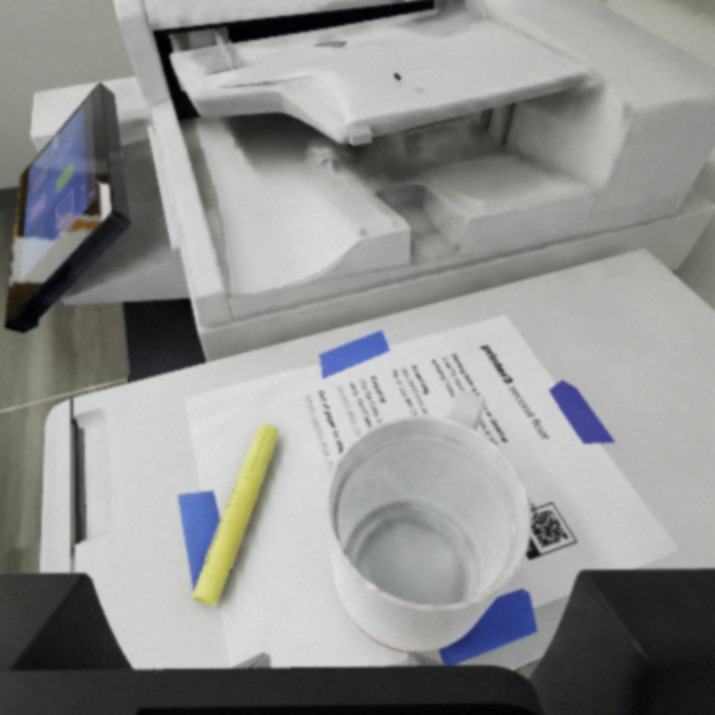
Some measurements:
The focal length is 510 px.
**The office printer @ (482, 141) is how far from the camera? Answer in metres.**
0.581 m.

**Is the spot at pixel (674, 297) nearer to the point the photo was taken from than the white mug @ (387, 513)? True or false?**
False.

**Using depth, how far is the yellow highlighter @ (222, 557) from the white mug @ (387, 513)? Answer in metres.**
0.101 m.

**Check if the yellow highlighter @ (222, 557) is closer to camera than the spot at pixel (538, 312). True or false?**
True.

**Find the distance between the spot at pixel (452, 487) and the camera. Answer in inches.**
10.9 in.

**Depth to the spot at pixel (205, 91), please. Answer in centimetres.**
47.1 cm.

